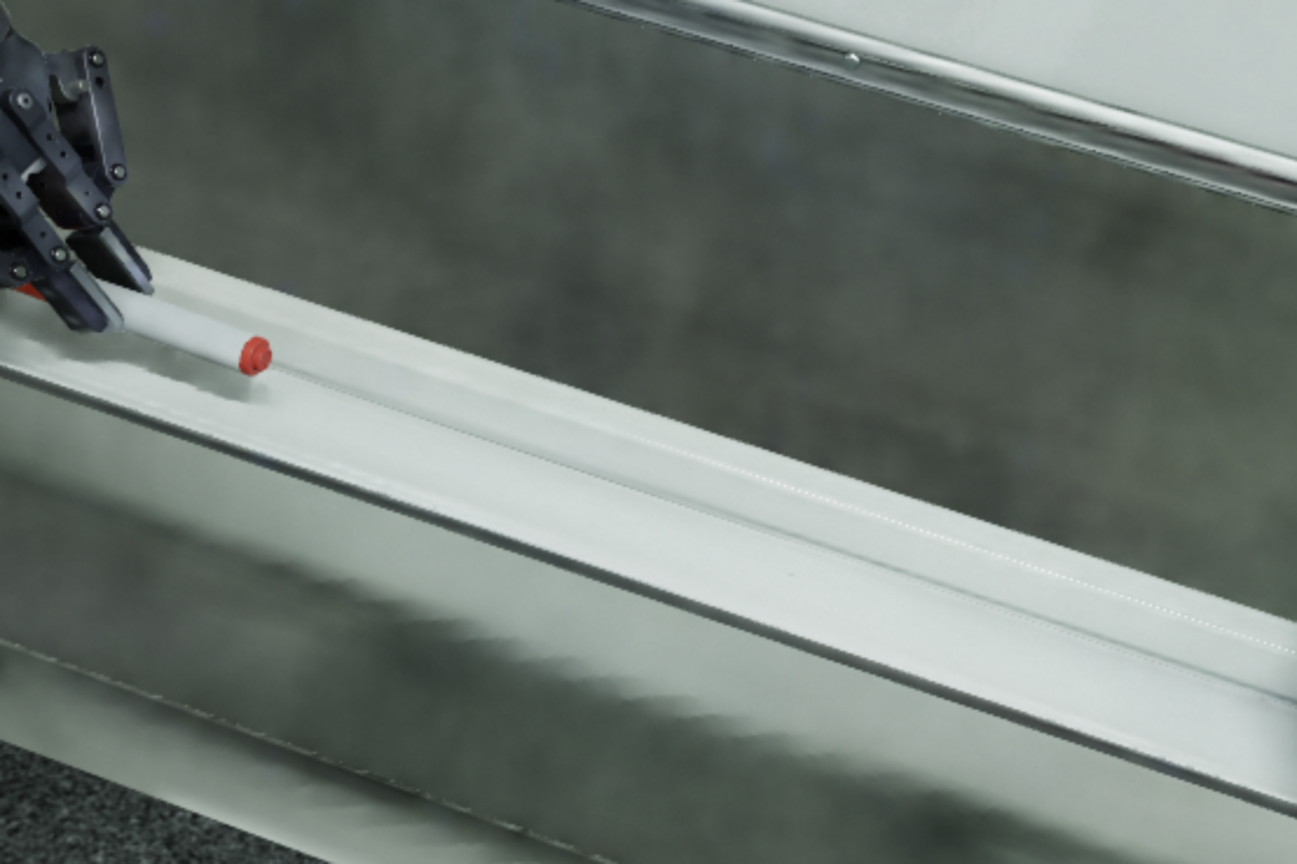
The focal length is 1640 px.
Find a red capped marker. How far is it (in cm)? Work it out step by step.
Pixel: (228, 352)
Edge pixels: (115, 306), (271, 361)
Size in the image = √((271 - 115)² + (361 - 306)²) = 165 px
True size ≈ 7.1 cm
Depth = focal length · true size / size in the image = 1640 · 7.1 / 165 = 70.6 cm
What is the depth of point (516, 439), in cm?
73.9
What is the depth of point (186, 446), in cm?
119.1
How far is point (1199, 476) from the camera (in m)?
0.993
